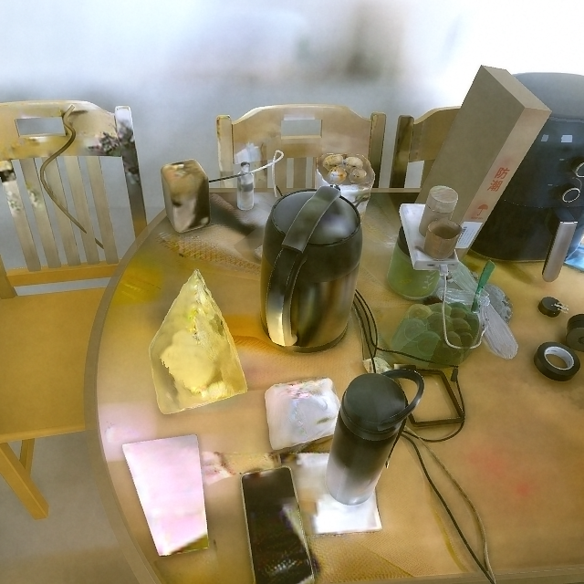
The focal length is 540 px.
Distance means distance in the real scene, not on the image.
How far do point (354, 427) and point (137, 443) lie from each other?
344mm

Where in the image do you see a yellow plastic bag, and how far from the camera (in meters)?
[183, 382], 0.723 meters

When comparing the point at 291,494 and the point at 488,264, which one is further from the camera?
the point at 488,264

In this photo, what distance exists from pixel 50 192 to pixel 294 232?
736 mm

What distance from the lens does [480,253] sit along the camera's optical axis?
1074mm

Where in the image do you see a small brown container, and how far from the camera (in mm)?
[441, 247], 844 mm

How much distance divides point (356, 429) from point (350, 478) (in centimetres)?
11.1

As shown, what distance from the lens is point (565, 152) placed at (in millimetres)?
896

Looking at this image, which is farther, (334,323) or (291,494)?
(334,323)

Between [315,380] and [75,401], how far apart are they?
1.993 feet

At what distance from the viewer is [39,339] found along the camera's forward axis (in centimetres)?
125.7

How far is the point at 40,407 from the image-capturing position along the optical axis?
1.137 meters

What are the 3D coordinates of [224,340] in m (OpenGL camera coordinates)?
(-0.097, -0.070, -0.777)

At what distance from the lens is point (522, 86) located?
2.887 feet

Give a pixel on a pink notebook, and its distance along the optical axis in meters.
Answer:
(172, 514), 0.699 meters

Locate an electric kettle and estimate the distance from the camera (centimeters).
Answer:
(322, 235), 74.2 centimeters

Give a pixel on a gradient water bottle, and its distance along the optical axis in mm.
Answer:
(353, 484), 672 mm

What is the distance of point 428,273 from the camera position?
946 mm

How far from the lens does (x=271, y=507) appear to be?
706 millimetres

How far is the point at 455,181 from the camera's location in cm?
97.0

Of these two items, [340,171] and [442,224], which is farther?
[340,171]

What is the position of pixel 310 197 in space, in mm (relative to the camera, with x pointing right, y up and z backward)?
(27, 138, -787)

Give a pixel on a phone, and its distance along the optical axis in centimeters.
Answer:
[276, 490], 72.2 centimeters
